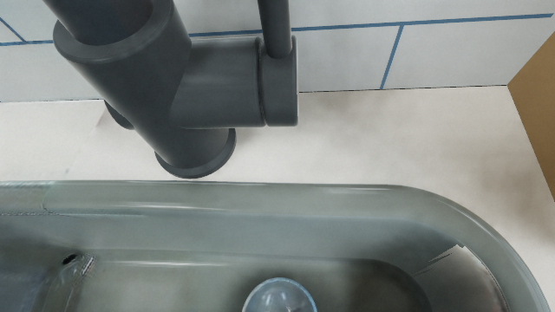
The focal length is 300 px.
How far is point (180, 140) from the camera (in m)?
0.103
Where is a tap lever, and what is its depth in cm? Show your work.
Location: (285, 82)
Edge pixels: (259, 63), (298, 63)
Apparent size = 298 - 259 = 39 px
Physical size ~ 1.1 cm
Depth = focal length * physical size / apparent size = 300 * 1.1 / 39 = 8.5 cm
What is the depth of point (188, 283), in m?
0.165
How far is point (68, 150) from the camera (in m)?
0.139
